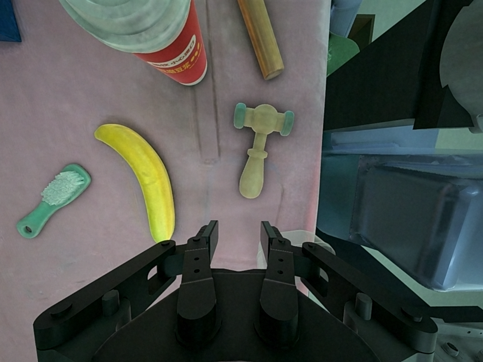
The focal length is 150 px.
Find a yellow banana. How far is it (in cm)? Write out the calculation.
Pixel: (143, 162)
Edges: (114, 124), (173, 228)
Size in pixels = √((173 − 114)² + (228 − 124)²) = 120 px
Real size ≈ 16.2 cm
Distance from the camera = focal length × real size / size in pixels = 150 × 16.2 / 120 = 20.2 cm
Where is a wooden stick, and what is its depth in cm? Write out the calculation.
Pixel: (251, 18)
Edges: (251, 40), (273, 33)
Size in pixels = √((273 − 251)² + (40 − 33)²) = 23 px
Real size ≈ 2.6 cm
Distance from the camera = focal length × real size / size in pixels = 150 × 2.6 / 23 = 17.0 cm
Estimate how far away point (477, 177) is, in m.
0.22
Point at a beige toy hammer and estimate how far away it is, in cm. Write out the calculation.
Pixel: (261, 123)
Edges: (260, 191), (264, 104)
Size in pixels = √((264 − 260)² + (191 − 104)²) = 87 px
Real size ≈ 11.2 cm
Distance from the camera = focal length × real size / size in pixels = 150 × 11.2 / 87 = 19.3 cm
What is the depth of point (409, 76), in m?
0.21
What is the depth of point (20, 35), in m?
0.19
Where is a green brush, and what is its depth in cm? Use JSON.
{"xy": [73, 186], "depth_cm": 22.3}
